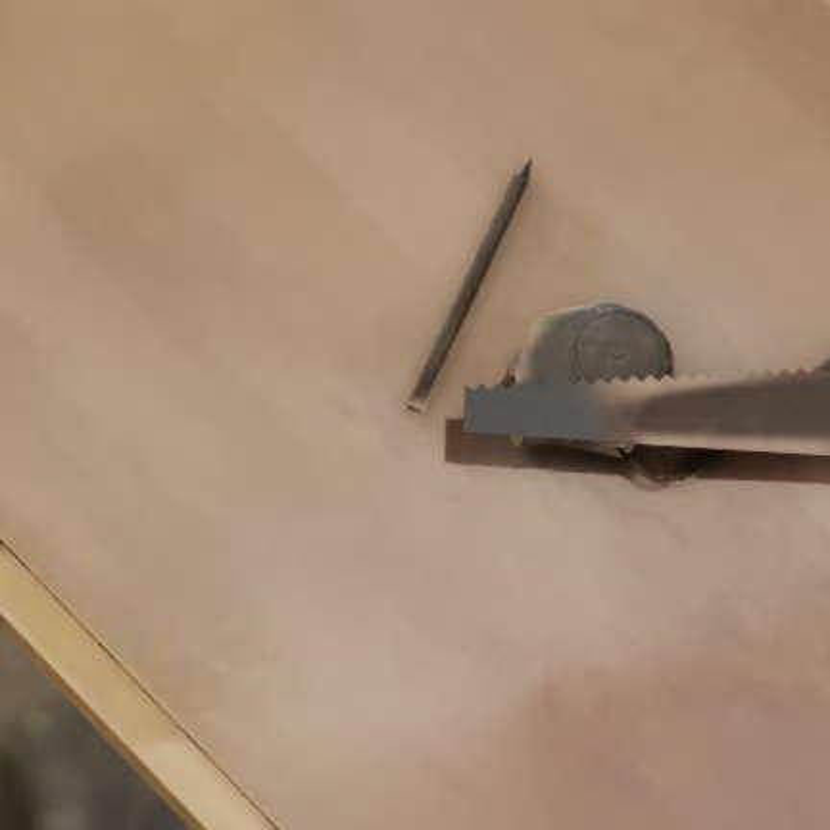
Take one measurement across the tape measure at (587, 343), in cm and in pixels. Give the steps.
True size ~ 6.6 cm
Edge pixels: (519, 347), (666, 339)
Apparent size = sqrt((666 - 519)**2 + (347 - 339)**2) = 147 px
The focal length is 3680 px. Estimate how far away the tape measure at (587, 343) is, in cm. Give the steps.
Depth = focal length * true size / apparent size = 3680 * 6.6 / 147 = 165.2 cm
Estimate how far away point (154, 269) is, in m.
1.708
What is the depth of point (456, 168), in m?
1.728
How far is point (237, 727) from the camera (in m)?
1.626
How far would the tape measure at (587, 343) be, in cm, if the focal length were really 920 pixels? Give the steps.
Depth = focal length * true size / apparent size = 920 * 6.6 / 147 = 41.3 cm
